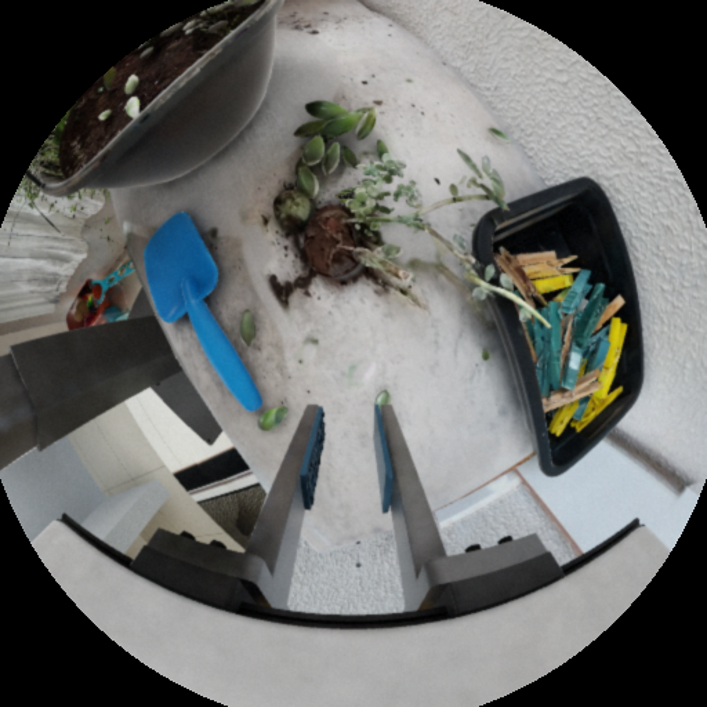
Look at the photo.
[request] I need to point straight at the blue plastic trowel seen at (187, 256). How much left/right, how much up/down in millimeters?
[reply] 143 mm left and 103 mm up
[request] How far should you strafe to line up with the green succulent cutting seen at (289, 210) in millimeters?
[reply] 46 mm left
[request] Which one is less far from the gripper tips: point (272, 285) or the yellow clothes peg seen at (548, 282)?
[reply] point (272, 285)
